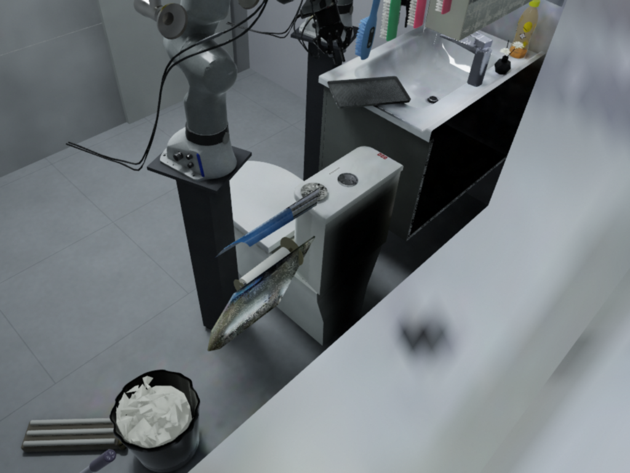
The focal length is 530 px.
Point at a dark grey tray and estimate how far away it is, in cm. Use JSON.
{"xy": [349, 88], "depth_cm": 190.6}
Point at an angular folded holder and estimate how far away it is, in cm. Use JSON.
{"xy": [233, 320], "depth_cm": 144.9}
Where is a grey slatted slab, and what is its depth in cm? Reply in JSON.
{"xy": [63, 429], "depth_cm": 179.5}
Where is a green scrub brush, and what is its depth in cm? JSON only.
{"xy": [389, 5], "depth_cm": 122.8}
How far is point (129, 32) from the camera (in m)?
2.787
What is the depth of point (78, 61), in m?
2.700
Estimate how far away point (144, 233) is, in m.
2.499
